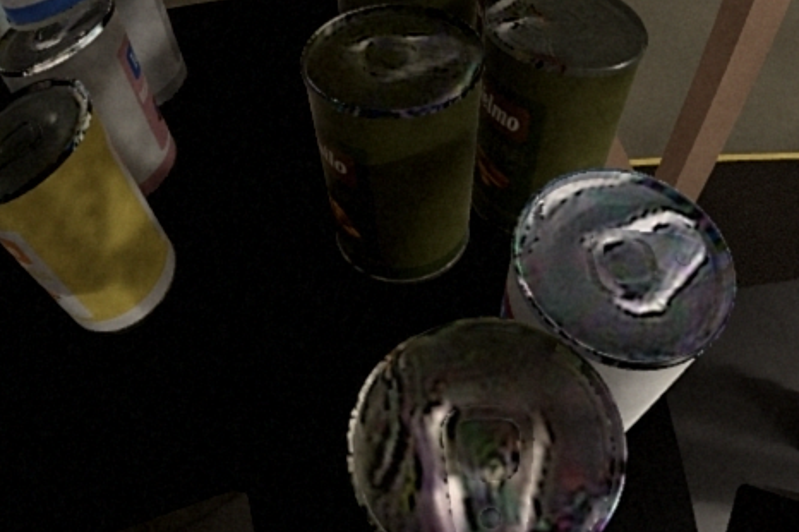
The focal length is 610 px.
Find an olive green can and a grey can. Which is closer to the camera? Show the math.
Olive green can: pixel (422, 74), depth ≈ 15.9 cm
Grey can: pixel (465, 417), depth ≈ 11.5 cm
Depths: 11.5 < 15.9
Answer: grey can
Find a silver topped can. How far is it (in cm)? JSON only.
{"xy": [606, 280], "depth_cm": 12.9}
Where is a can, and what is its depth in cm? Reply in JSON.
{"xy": [110, 246], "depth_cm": 18.3}
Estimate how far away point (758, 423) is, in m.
0.71
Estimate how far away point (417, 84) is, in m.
0.16
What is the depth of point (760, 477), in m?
0.68
